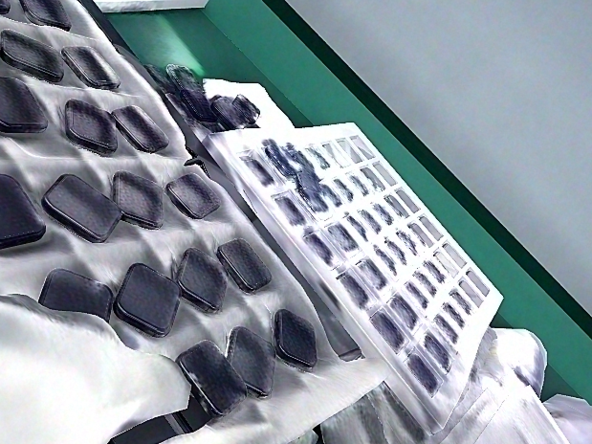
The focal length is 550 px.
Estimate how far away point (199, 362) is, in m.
0.33
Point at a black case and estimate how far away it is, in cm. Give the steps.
Pixel: (214, 394)
Opposite edges: (188, 348), (233, 408)
Size in pixels = √((233 - 188)² + (408 - 348)²) = 75 px
Physical size ≈ 4.5 cm
Distance from the camera = focal length · physical size / size in pixels = 550 · 4.5 / 75 = 33.0 cm
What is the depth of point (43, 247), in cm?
32.2
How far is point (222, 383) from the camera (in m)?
0.34
